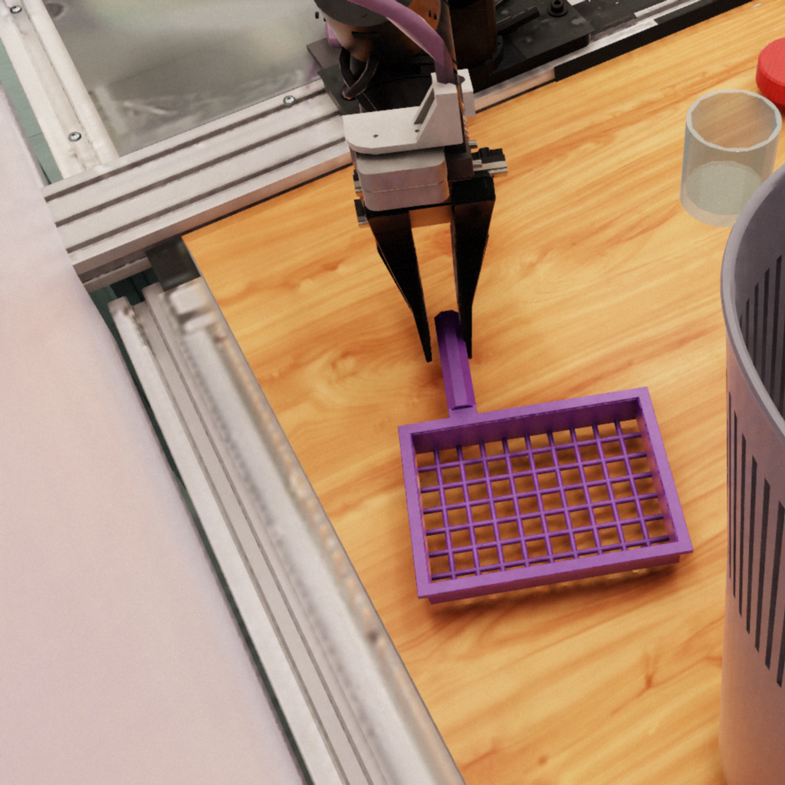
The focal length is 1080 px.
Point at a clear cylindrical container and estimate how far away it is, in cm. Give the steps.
Pixel: (721, 157)
Endpoints: (724, 227), (736, 89)
Apparent span = sqrt((736 - 724)**2 + (227 - 89)**2) = 139 px
True span ~ 8.8 cm
Depth = focal length * true span / apparent span = 1080 * 8.8 / 139 = 68.4 cm
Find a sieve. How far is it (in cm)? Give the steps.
Pixel: (620, 405)
Endpoints: (402, 463), (656, 420)
Apparent span = sqrt((656 - 402)**2 + (463 - 420)**2) = 258 px
True span ~ 14.1 cm
Depth = focal length * true span / apparent span = 1080 * 14.1 / 258 = 59.0 cm
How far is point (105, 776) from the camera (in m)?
0.204
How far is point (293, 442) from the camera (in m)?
0.634
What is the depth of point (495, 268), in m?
0.706
